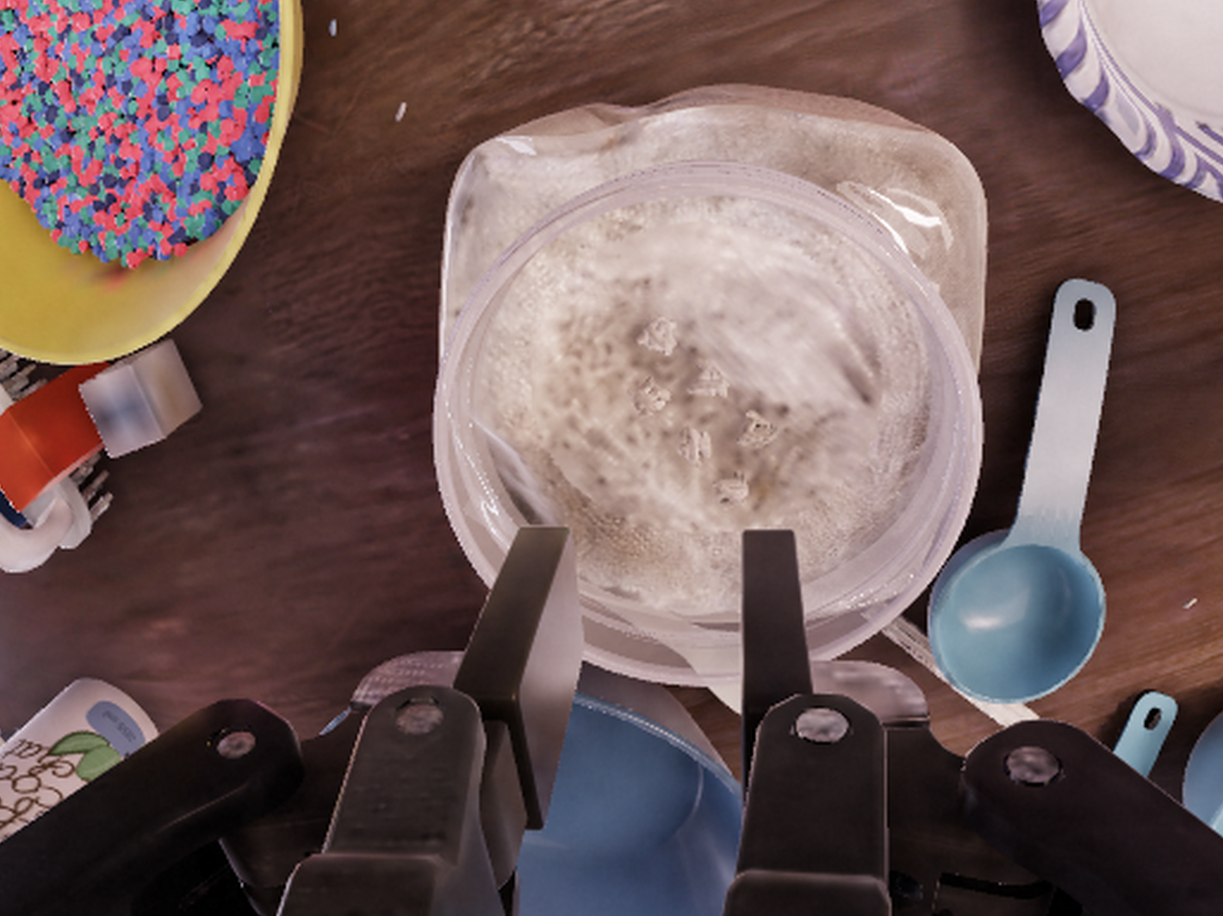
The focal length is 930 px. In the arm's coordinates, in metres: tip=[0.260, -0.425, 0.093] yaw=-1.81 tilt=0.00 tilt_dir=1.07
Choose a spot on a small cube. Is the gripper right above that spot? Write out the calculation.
Small cube: at (144, 418)
Where the gripper would land: (684, 427)
Gap right in the picture ≈ -0.193 m
Gap up in the picture ≈ -0.033 m
Picture right, in the arm's axes = (cos(yaw), sin(yaw)) = (cos(-1.81), sin(-1.81)) = (-0.237, -0.972)
Picture up, in the arm's axes = (-sin(yaw), cos(yaw)) = (0.972, -0.237)
Move = gap right × picture right + gap up × picture up = -0.193 × (-0.237, -0.972) + (-0.033) × (0.972, -0.237) = (0.014, 0.195) m
Goal = tip + move = (0.260, -0.425) + (0.014, 0.195) = (0.274, -0.230) m
Distance to move = √(0.014² + 0.195²) = 0.196 m
Lined up (within 0.02 m)? 0.196 ≥ 0.02, so no
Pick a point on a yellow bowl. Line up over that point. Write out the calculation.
Yellow bowl: at (63, 292)
Where the gripper would land: (684, 427)
Gap right in the picture ≈ -0.207 m
Gap up in the picture ≈ 0.016 m
Picture right, in the arm's axes = (cos(yaw), sin(yaw)) = (cos(-1.81), sin(-1.81)) = (-0.237, -0.972)
Picture up, in the arm's axes = (-sin(yaw), cos(yaw)) = (0.972, -0.237)
Move = gap right × picture right + gap up × picture up = -0.207 × (-0.237, -0.972) + 0.016 × (0.972, -0.237) = (0.065, 0.197) m
Goal = tip + move = (0.260, -0.425) + (0.065, 0.197) = (0.325, -0.228) m
Distance to move = √(0.065² + 0.197²) = 0.207 m
Lined up before moving (within 0.02 m)? 0.207 ≥ 0.02, so no
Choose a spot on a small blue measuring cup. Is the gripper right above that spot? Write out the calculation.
Small blue measuring cup: at (983, 635)
Where the gripper would land: (684, 427)
Gap right in the picture ≈ 0.098 m
Gap up in the picture ≈ -0.127 m
Picture right, in the arm's axes = (cos(yaw), sin(yaw)) = (cos(-1.81), sin(-1.81)) = (-0.237, -0.972)
Picture up, in the arm's axes = (-sin(yaw), cos(yaw)) = (0.972, -0.237)
Move = gap right × picture right + gap up × picture up = 0.098 × (-0.237, -0.972) + (-0.127) × (0.972, -0.237) = (-0.147, -0.065) m
Goal = tip + move = (0.260, -0.425) + (-0.147, -0.065) = (0.113, -0.490) m
Distance to move = √((-0.147)² + (-0.065)²) = 0.161 m
Lined up (within 0.02 m)? 0.161 ≥ 0.02, so no
